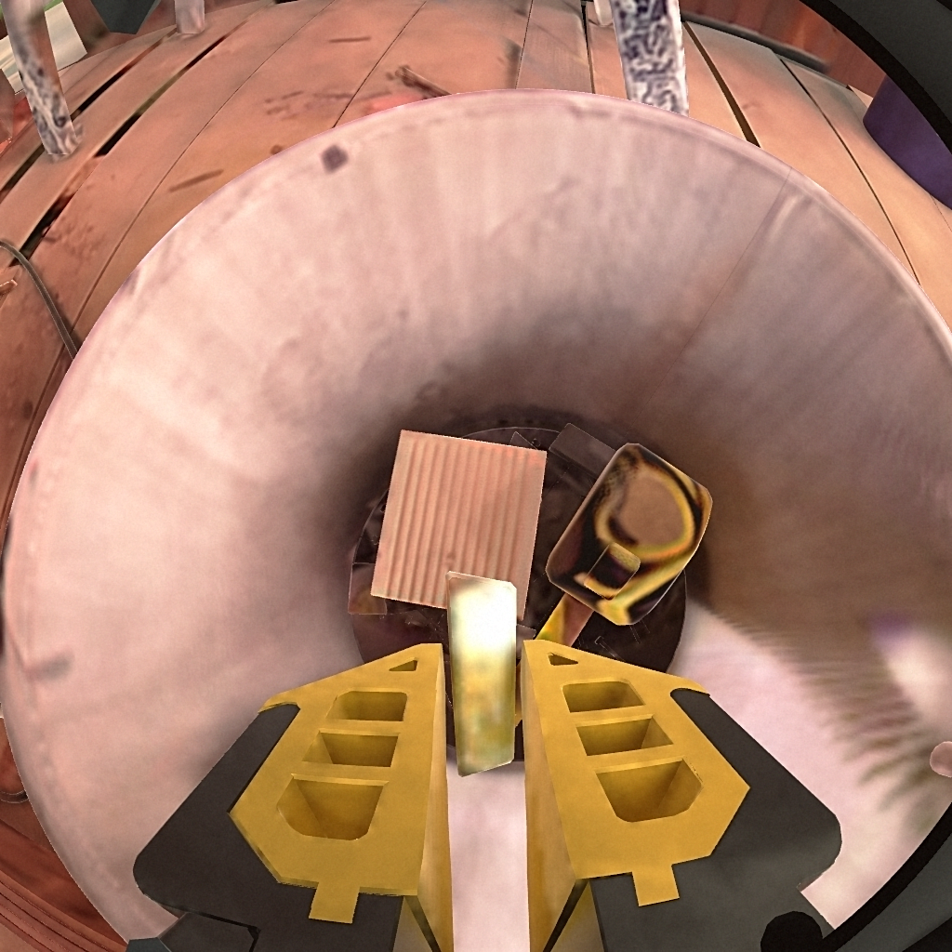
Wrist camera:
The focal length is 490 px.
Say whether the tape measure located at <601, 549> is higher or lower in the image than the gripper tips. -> Higher.
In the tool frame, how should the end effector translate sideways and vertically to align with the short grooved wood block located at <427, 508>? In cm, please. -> Left: 2.1cm, down: 3.2cm.
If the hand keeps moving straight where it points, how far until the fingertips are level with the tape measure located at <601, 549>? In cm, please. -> 10.1cm.
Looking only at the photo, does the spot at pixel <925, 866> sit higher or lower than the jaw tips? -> Lower.
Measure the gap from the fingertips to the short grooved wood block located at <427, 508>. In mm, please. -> 128mm.
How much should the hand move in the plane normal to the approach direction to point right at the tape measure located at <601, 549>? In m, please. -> Right: 0.054m, down: 0.042m.
